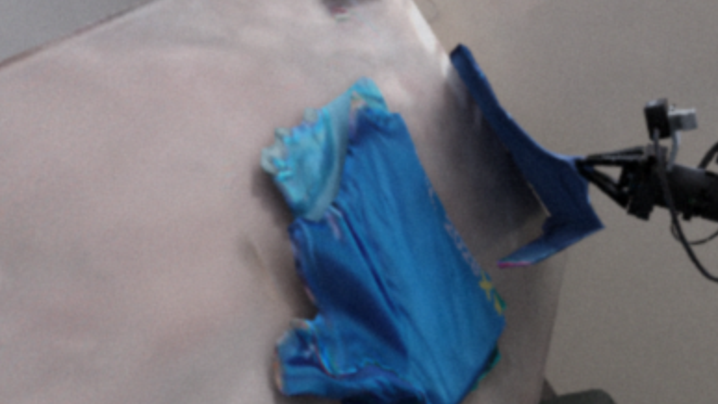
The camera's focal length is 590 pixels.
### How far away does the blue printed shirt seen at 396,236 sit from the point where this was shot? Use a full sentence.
Looking through the camera, the blue printed shirt seen at 396,236 is about 66.4 cm away.

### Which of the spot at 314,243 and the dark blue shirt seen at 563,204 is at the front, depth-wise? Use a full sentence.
Of the spot at 314,243 and the dark blue shirt seen at 563,204, the lower depth value goes to the spot at 314,243.

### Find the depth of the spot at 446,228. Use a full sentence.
The camera is separated from the spot at 446,228 by 77.3 cm.

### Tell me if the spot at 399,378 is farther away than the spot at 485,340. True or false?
false

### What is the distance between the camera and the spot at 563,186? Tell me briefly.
The spot at 563,186 sits 80.4 cm from the camera.

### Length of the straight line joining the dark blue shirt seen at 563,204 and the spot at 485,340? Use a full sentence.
Measured in 3D, the distance from the dark blue shirt seen at 563,204 to the spot at 485,340 is 25.4 cm.

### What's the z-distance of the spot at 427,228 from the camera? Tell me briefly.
The spot at 427,228 is at a depth of 71.9 cm.

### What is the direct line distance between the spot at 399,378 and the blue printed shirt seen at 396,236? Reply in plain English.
Straight-line distance, the spot at 399,378 to the blue printed shirt seen at 396,236: 15.6 cm.

